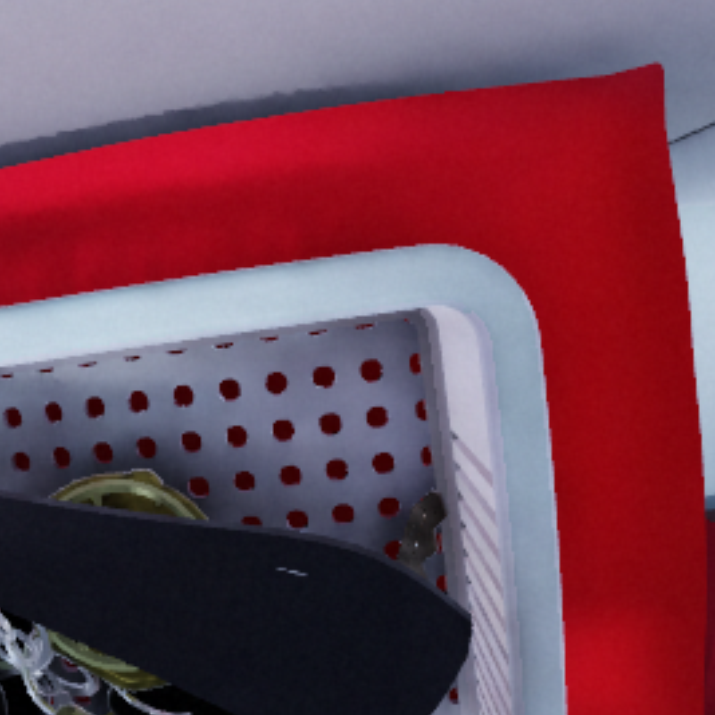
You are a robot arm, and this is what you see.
the keychain @ (228, 595) distance to camera = 10 cm
distance from camera to the point at (598, 25) = 14 cm
farther object (the point at (121, 710) | the point at (202, 451)) = the point at (202, 451)
proximity winner the point at (81, 689) vs the point at (170, 336) = the point at (170, 336)
the point at (17, 445)/the point at (354, 606) closer to camera = the point at (354, 606)
the point at (17, 445) distance from the keychain @ (228, 595) = 7 cm
